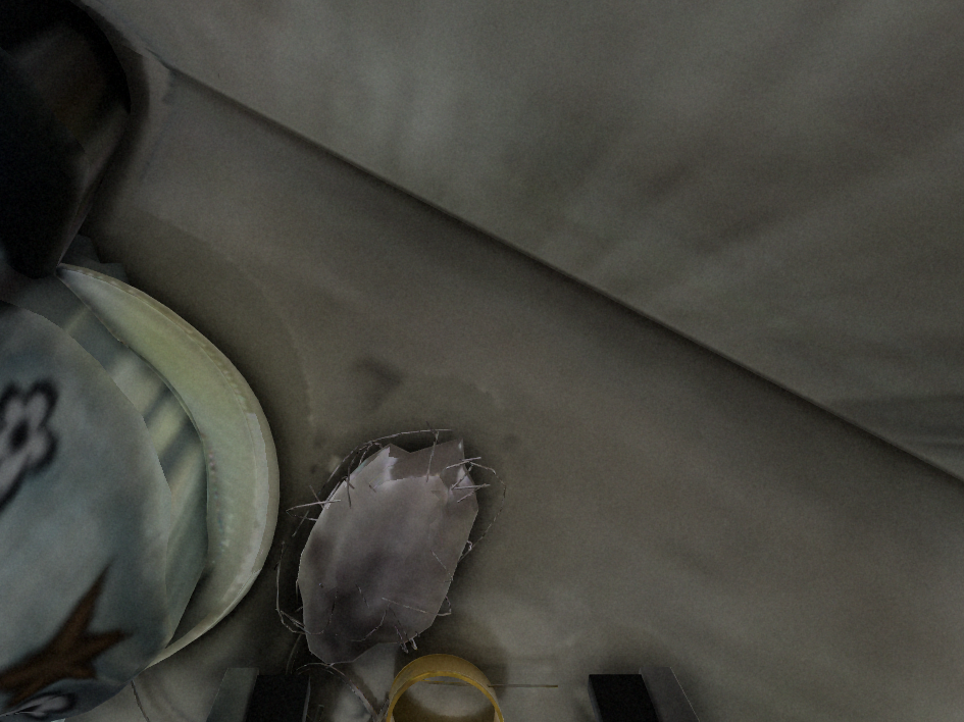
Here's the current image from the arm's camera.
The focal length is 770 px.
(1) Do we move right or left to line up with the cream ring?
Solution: Left.
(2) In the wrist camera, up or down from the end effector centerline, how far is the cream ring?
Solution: 2 inches up.
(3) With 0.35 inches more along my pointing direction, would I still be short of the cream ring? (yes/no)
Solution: Yes.
